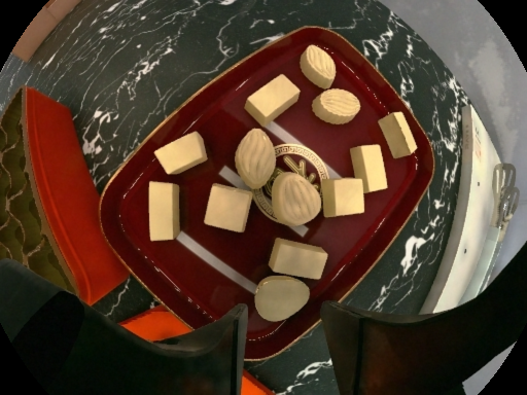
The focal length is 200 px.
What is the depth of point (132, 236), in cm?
12.2
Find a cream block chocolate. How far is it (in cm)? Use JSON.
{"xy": [348, 192], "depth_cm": 12.2}
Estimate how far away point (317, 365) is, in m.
0.141
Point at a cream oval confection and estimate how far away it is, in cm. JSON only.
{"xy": [258, 150], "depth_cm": 11.6}
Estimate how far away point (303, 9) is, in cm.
14.1
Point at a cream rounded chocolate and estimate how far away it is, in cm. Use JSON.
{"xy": [288, 299], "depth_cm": 11.9}
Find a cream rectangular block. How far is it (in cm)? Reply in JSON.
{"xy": [276, 100], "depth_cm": 11.9}
